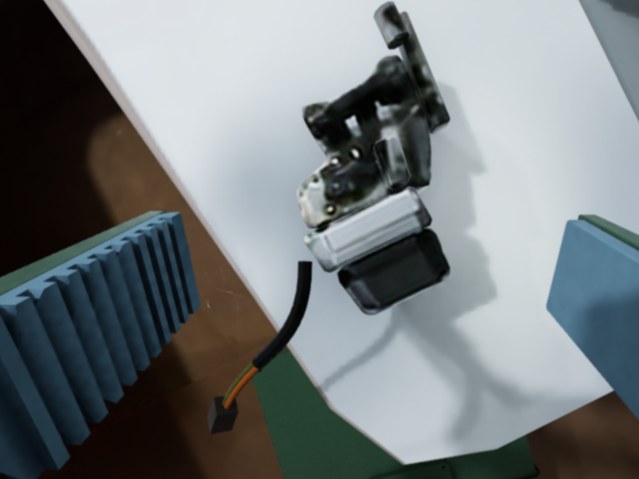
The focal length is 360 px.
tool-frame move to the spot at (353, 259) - left: 6 mm; down: 16 mm; forward: 38 mm
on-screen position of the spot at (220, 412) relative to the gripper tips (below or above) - below
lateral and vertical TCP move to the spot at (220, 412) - left: 59 mm; down: 77 mm
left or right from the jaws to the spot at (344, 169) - left
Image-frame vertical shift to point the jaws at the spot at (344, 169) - up
